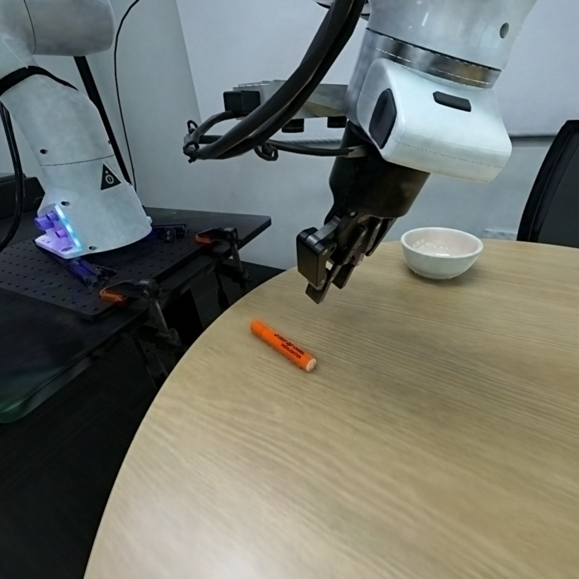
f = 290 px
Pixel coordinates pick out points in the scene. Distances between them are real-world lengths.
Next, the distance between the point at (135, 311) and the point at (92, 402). roughly 113.6 cm
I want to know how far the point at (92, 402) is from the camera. roughly 124.6 cm
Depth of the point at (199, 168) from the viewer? roughly 181.7 cm
